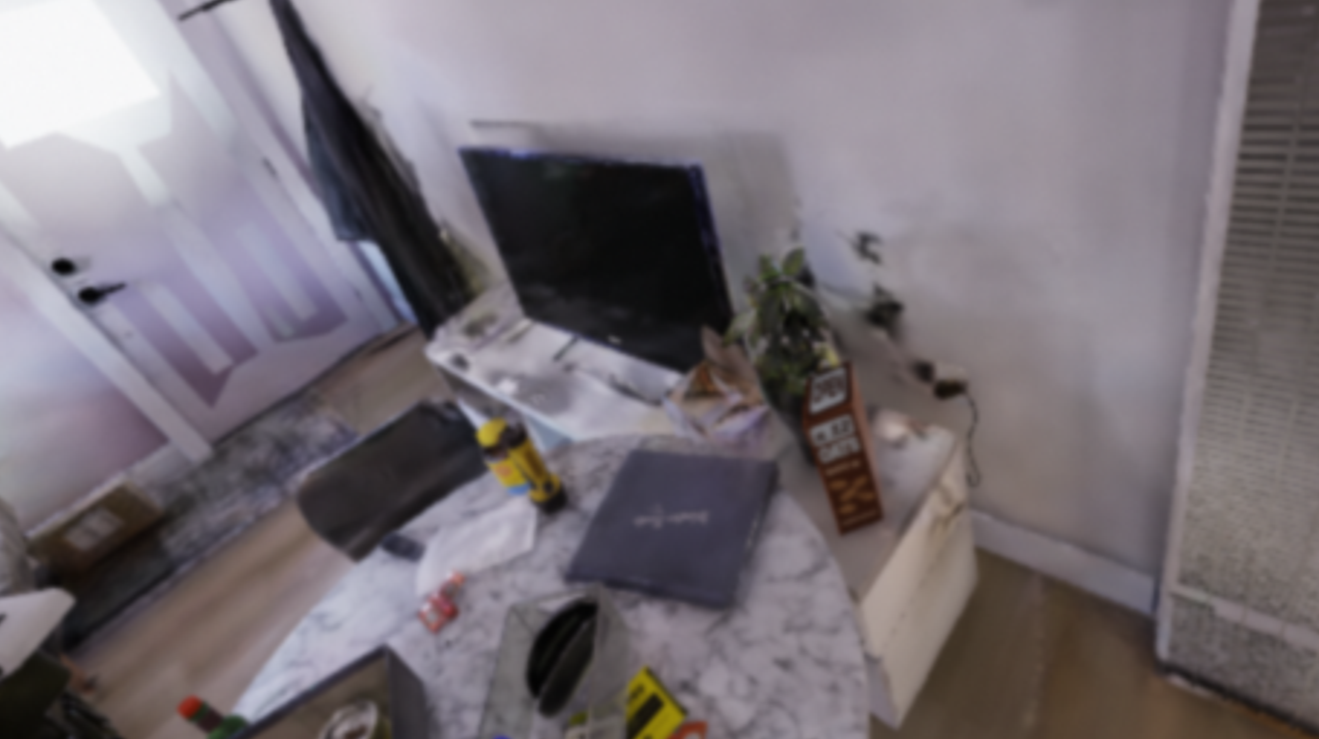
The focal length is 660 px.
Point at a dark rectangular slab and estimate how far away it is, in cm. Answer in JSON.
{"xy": [665, 554], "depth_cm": 111.3}
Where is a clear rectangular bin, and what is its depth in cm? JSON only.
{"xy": [514, 702], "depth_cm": 92.4}
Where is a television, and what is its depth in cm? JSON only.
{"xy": [575, 233], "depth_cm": 169.0}
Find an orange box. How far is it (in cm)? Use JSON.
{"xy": [842, 421], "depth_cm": 110.4}
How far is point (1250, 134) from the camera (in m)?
0.782
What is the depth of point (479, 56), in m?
1.912
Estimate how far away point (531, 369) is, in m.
1.969
